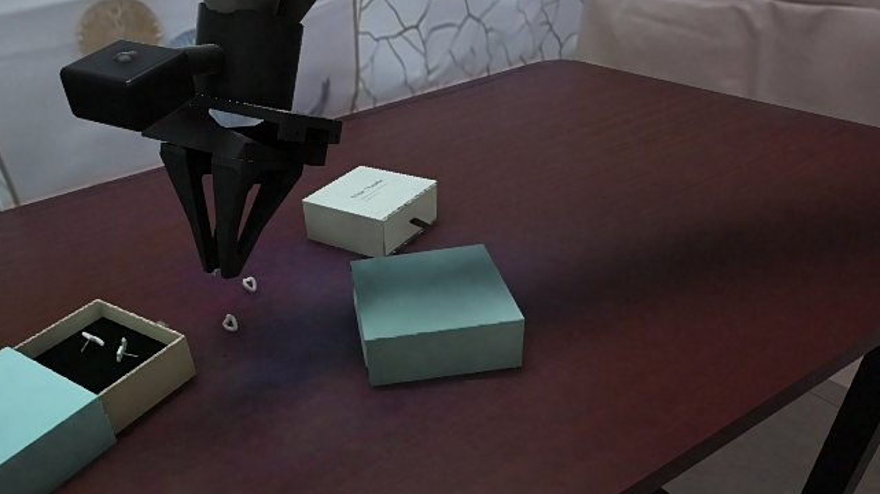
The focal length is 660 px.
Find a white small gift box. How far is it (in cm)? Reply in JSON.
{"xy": [368, 213], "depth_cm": 50.5}
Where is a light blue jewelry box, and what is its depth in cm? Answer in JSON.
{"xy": [32, 430], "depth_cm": 33.8}
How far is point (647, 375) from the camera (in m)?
0.380
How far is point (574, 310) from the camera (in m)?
0.438
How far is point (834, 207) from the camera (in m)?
0.516
